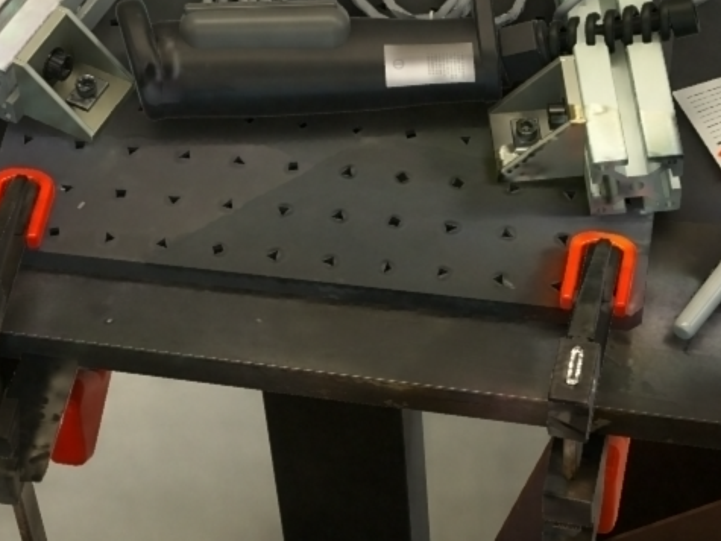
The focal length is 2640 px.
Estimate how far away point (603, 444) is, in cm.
115.9
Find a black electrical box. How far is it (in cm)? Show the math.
Pixel: (234, 41)
Endpoints: (129, 64), (576, 29)
Size in the image = √((576 - 129)² + (64 - 29)²) = 448 px
Real size ≈ 20.6 cm
Distance = focal length · real size / size in the image = 2640 · 20.6 / 448 = 121.4 cm
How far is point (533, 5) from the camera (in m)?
1.267
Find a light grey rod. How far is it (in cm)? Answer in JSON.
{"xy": [708, 295], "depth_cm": 114.9}
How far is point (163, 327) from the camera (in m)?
1.177
